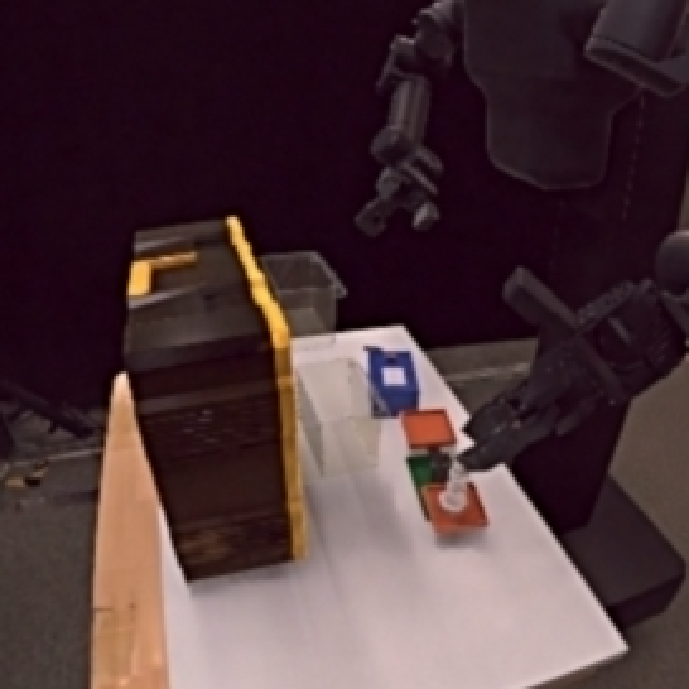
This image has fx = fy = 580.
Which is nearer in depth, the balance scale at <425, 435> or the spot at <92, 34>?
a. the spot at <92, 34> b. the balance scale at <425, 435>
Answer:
b
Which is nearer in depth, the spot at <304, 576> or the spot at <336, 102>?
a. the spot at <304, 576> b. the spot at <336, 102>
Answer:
a
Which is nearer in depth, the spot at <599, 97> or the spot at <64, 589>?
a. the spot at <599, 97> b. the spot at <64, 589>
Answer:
a
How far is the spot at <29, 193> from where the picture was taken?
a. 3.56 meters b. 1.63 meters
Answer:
b
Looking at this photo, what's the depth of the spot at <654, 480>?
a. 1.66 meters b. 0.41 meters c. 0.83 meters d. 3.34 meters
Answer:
a
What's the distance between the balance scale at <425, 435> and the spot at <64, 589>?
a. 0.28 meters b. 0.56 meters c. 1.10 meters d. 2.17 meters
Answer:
c
